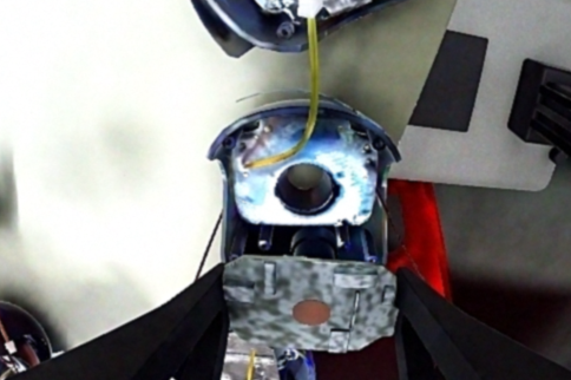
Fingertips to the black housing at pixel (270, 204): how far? 57 millimeters
